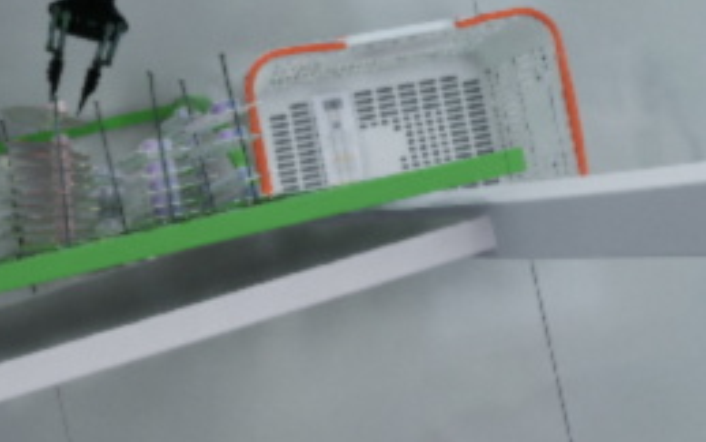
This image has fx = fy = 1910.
Relative to the camera, the spot at pixel column 603, row 58 sits at a depth of 3.20 meters.
Relative to the camera, the white pack at column 342, row 154 sits at a depth of 3.06 meters.
The distance from the camera to the spot at pixel column 652, row 342 is 3.21 meters.
